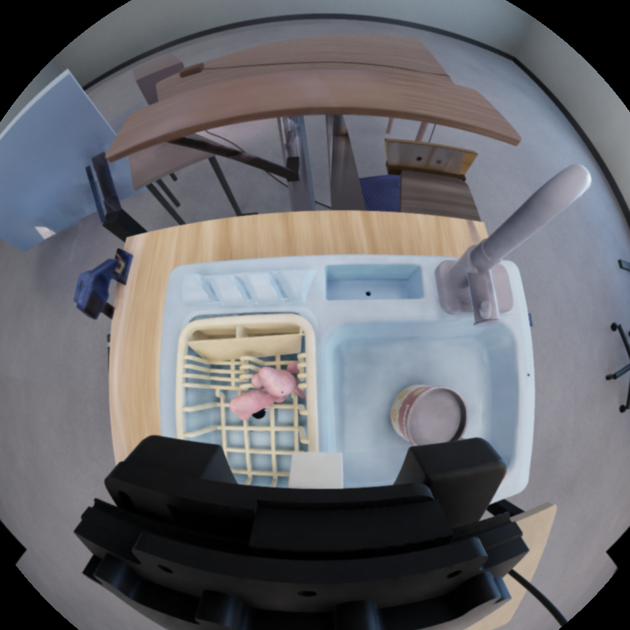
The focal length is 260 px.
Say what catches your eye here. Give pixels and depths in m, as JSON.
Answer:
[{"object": "pink toy animal", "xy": [258, 400], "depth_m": 0.224}, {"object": "blue clamp", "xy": [90, 300], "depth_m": 0.267}, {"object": "gray faucet spout", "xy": [543, 212], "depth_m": 0.102}, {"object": "yellow dish rack", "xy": [213, 336], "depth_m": 0.266}]

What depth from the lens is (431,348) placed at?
0.904 ft

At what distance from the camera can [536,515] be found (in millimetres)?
252

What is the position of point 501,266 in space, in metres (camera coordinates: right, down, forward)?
(0.196, -0.055, 0.227)

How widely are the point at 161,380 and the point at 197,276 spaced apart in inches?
4.24

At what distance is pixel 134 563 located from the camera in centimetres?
2.0

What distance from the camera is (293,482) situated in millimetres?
121

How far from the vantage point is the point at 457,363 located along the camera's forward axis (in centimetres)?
27.1

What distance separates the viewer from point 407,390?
252 millimetres

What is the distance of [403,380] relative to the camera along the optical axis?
26.9cm

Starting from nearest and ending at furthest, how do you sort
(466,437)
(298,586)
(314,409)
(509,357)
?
1. (298,586)
2. (314,409)
3. (509,357)
4. (466,437)

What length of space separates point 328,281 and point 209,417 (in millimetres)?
199

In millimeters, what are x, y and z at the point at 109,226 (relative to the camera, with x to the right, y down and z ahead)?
(-726, -326, 700)

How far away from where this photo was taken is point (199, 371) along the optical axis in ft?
0.827

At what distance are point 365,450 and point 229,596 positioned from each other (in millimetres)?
264

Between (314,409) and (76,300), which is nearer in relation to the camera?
(314,409)

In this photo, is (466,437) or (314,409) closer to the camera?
(314,409)

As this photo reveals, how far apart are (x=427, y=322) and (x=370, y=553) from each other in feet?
0.757
